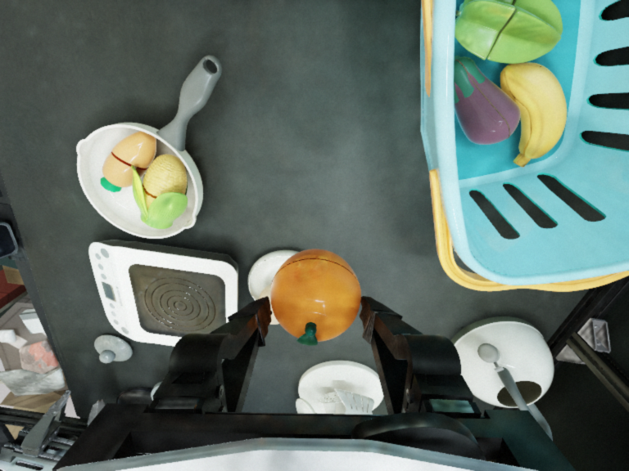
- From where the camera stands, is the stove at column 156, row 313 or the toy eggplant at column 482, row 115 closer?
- The toy eggplant.
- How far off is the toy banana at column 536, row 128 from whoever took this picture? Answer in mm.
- 250 millimeters.
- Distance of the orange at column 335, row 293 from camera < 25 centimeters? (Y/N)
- Y.
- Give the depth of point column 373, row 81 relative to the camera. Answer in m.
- 0.265 meters.
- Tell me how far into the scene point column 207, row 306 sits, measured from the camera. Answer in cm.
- 36.1 centimeters.
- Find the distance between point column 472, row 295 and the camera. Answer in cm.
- 37.6 centimeters.
